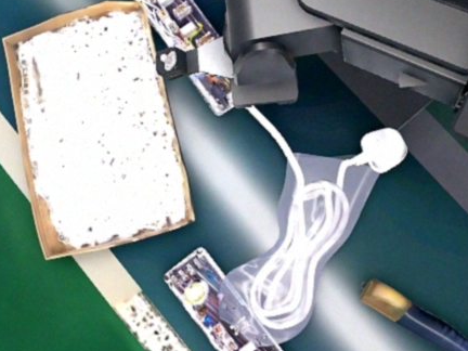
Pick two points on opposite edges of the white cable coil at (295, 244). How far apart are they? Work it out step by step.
True size ≈ 24.5 cm
Edges: (242, 335), (348, 155)
Size in pixels = sqrt((348 - 242)^2 + (335 - 155)^2) = 209 px
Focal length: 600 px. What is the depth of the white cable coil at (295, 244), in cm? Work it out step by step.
Depth = focal length * true size / size in pixels = 600 * 24.5 / 209 = 70.3 cm
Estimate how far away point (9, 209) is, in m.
0.782
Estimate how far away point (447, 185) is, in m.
1.432
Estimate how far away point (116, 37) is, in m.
0.774
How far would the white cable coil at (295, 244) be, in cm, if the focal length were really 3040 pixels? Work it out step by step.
Depth = focal length * true size / size in pixels = 3040 * 24.5 / 209 = 356.4 cm
